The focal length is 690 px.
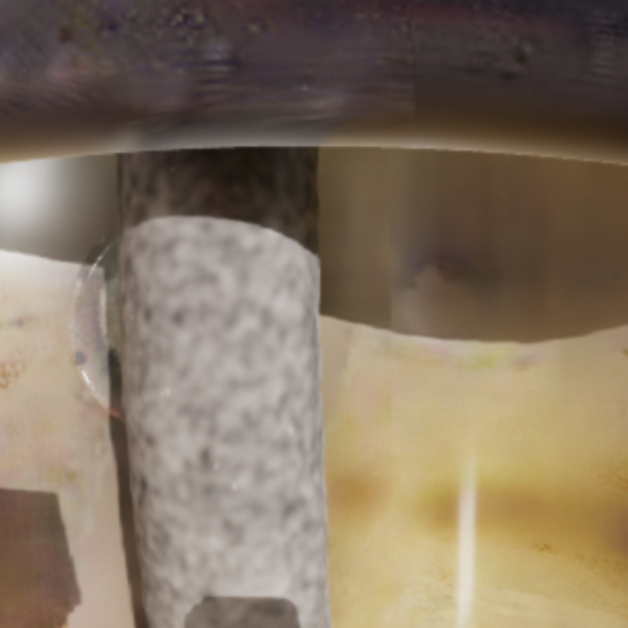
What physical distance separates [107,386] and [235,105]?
0.113 m

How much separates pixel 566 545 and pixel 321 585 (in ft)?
0.329

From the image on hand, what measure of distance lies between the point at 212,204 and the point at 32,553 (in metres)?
0.117

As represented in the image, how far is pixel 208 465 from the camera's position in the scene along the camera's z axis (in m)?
0.159

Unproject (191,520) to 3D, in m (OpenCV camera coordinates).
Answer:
(-0.030, 0.049, 0.160)

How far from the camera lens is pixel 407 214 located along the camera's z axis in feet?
0.803

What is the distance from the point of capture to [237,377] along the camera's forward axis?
160 millimetres

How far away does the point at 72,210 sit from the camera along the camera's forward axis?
19.5 centimetres

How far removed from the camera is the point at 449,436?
24.6cm

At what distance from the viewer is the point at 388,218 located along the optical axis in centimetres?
24.2

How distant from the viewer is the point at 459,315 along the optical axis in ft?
0.808

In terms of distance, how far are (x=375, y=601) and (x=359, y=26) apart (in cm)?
20.7

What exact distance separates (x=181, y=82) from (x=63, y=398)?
0.118m

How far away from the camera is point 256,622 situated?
0.160 meters

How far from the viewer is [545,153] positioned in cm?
12.4

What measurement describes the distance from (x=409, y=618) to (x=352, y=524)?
1.93 inches

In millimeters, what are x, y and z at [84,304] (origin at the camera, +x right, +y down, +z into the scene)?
(-67, -4, 195)

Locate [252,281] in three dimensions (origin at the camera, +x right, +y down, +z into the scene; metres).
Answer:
(-0.014, -0.008, 0.161)
